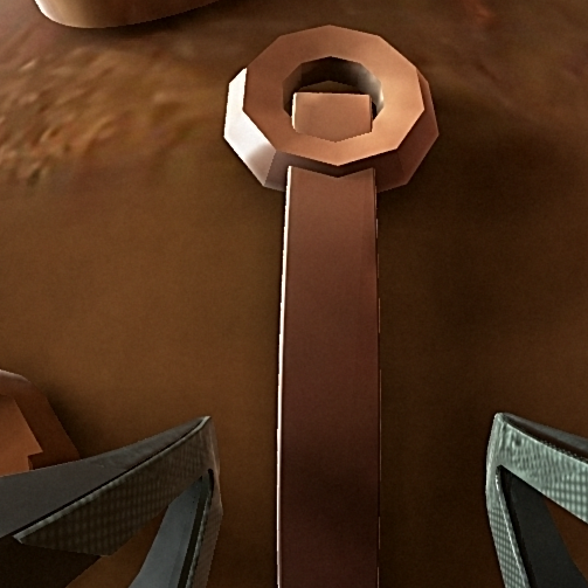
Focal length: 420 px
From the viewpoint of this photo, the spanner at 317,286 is 4 inches away.
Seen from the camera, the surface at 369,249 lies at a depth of 4 inches.
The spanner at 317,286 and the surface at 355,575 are 3 inches apart.
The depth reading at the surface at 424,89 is 5 inches.
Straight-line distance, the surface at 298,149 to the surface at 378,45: 2 inches.
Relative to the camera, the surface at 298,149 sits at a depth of 4 inches.
